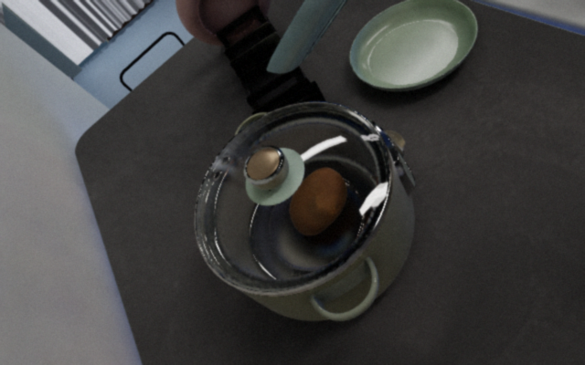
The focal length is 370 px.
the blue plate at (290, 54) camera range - 0.38m.
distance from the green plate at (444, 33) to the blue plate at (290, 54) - 0.35m.
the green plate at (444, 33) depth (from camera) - 0.61m.
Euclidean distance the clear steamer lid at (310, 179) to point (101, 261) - 0.48m.
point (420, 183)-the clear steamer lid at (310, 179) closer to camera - The clear steamer lid at (310, 179).
